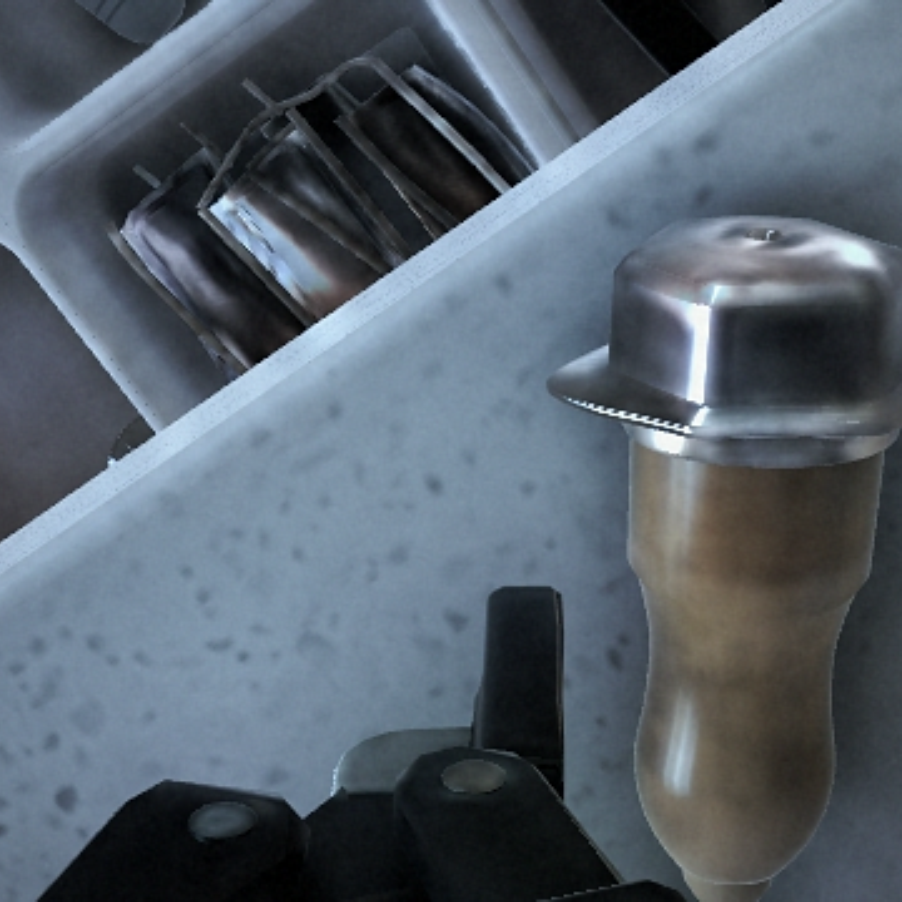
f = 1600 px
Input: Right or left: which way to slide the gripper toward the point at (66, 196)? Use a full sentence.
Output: To line up with the point at (66, 196), the gripper must shift left.
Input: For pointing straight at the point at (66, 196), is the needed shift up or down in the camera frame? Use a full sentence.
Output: To point right at the point at (66, 196), the image-frame shift for the gripper is up.
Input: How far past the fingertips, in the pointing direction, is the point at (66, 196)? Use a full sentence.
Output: For the fingertips to be even with the point at (66, 196), the arm must advance 16.9 centimetres.
